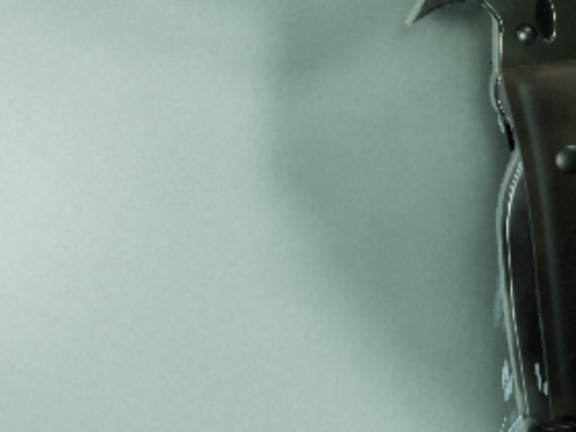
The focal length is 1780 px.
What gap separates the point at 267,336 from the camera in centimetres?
24.6

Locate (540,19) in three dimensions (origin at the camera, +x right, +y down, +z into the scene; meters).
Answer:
(0.032, -0.025, 0.228)

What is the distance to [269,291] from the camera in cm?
24.5

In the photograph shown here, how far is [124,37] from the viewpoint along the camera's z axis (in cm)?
23.7

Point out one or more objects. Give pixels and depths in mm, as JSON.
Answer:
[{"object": "hammer keychain", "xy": [542, 21], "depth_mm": 228}]

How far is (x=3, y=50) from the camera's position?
0.24 metres

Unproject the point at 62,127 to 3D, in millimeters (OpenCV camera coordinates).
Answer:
(-30, -12, 240)

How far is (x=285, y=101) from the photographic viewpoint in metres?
0.24

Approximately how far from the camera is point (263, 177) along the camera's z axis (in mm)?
241

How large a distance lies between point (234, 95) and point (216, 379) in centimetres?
4.0

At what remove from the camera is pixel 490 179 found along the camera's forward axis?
24.2 cm

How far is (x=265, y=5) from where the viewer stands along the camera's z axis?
23.6 cm

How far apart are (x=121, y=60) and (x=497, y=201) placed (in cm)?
5.4
